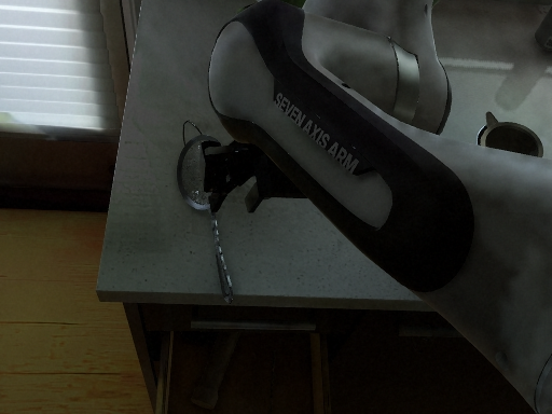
- depth from camera for the silver strainer @ (222, 273)
(A) 1162 mm (B) 1866 mm (C) 2997 mm (D) 724 mm
- (D)
- Along the viewing direction, how far away is the spot at pixel (283, 402)?
(A) 1741 mm (B) 963 mm
- (B)
- Quick one: the spot at pixel (443, 54) nearer the lens than the spot at pixel (289, 32)?
(A) No (B) Yes
- (A)
- Checking: how far is the spot at pixel (390, 249) from my camera right now?
(A) 262 mm (B) 43 mm (C) 79 mm (D) 144 mm
- (A)
- For this image, determine the depth of the spot at pixel (397, 277).
(A) 380 mm (B) 267 mm
- (B)
- Between the spot at pixel (440, 339) and the spot at pixel (153, 284), what's closest to the camera?
(A) the spot at pixel (440, 339) (B) the spot at pixel (153, 284)
- (B)
- distance the spot at pixel (440, 339) and the spot at pixel (443, 54)
(A) 181 mm (B) 297 mm (C) 110 mm (D) 488 mm
- (D)
